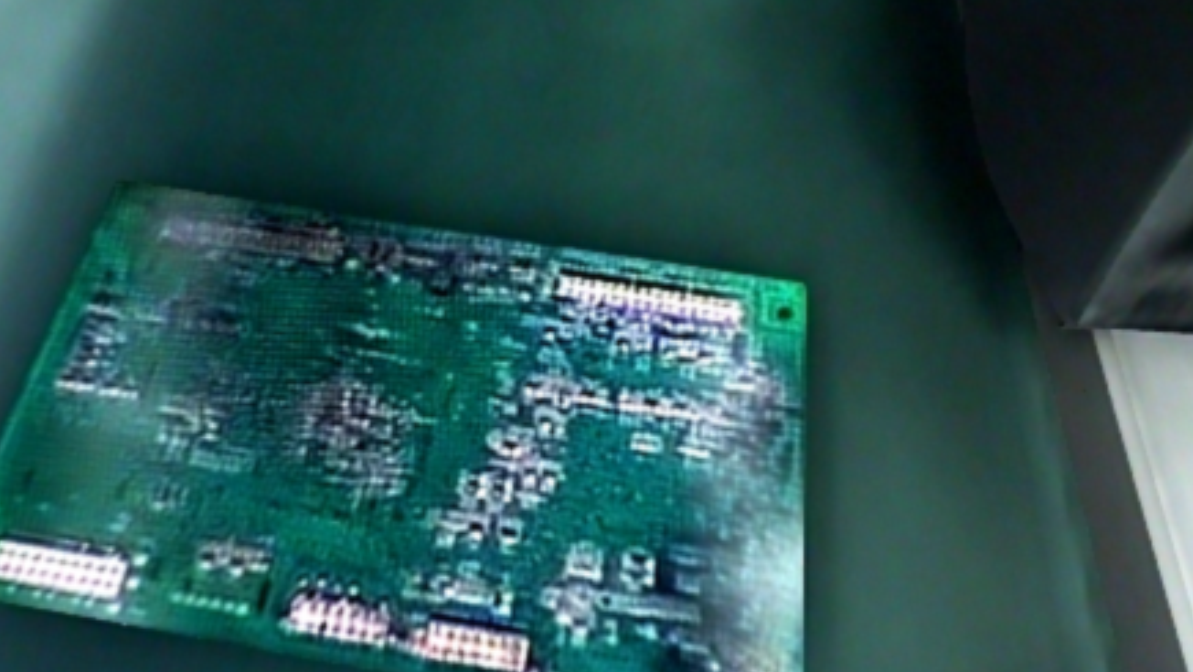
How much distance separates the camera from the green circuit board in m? 0.098
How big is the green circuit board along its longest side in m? 0.163
